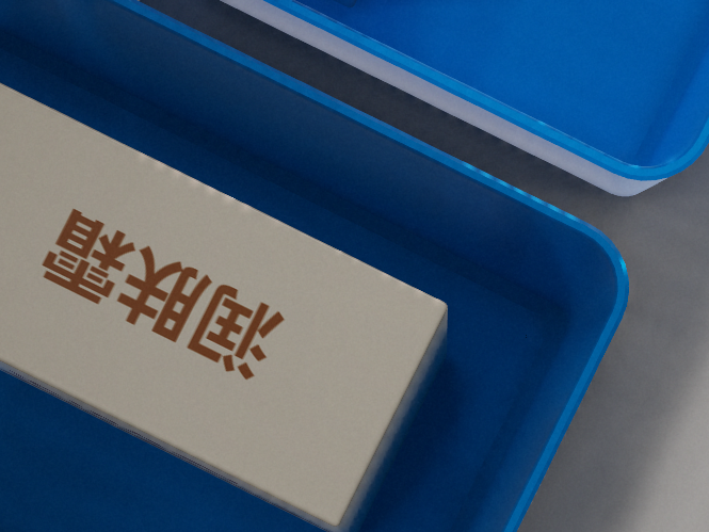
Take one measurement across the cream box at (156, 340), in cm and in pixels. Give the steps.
Real size ≈ 4.1 cm
Endpoints: (114, 426), (228, 196)
Apparent size = √((228 - 114)² + (426 - 196)²) = 257 px
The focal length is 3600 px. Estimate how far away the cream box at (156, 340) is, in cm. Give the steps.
Depth = focal length × real size / apparent size = 3600 × 4.1 / 257 = 57.4 cm
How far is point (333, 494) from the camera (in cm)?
57.3
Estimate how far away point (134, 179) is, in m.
0.577
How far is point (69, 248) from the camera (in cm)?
57.6
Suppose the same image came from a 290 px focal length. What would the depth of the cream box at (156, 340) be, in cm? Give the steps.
Depth = focal length × real size / apparent size = 290 × 4.1 / 257 = 4.6 cm
